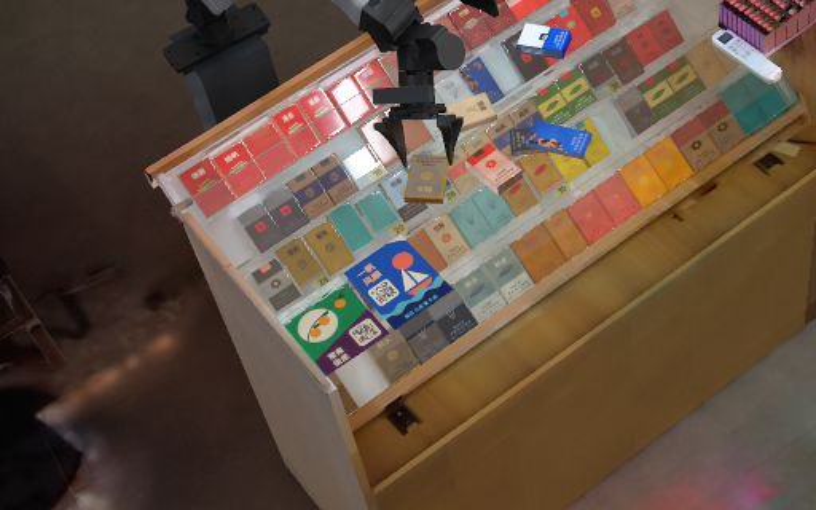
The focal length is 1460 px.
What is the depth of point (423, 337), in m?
2.67
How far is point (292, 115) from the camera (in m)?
2.67
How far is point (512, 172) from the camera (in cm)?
242.2
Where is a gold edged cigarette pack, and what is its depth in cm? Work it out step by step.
Pixel: (431, 184)
Edge pixels: (408, 176), (445, 182)
Size in the image = sqrt((445 - 408)**2 + (182 - 176)**2) = 37 px
True size ~ 6.6 cm
Depth = focal length * true size / size in the image = 1460 * 6.6 / 37 = 260.4 cm
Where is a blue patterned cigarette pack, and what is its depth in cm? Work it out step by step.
Pixel: (552, 136)
Edge pixels: (529, 133), (588, 146)
Size in the image = sqrt((588 - 529)**2 + (146 - 133)**2) = 60 px
True size ~ 10.2 cm
Depth = focal length * true size / size in the image = 1460 * 10.2 / 60 = 248.2 cm
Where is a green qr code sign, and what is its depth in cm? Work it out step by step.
Pixel: (330, 345)
Edge pixels: (301, 347), (363, 304)
Size in the image = sqrt((363 - 301)**2 + (347 - 304)**2) = 75 px
True size ~ 12.1 cm
Depth = focal length * true size / size in the image = 1460 * 12.1 / 75 = 235.5 cm
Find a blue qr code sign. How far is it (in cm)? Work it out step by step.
Pixel: (386, 286)
Edge pixels: (371, 305), (423, 258)
Size in the image = sqrt((423 - 371)**2 + (305 - 258)**2) = 70 px
True size ~ 11.8 cm
Depth = focal length * true size / size in the image = 1460 * 11.8 / 70 = 246.1 cm
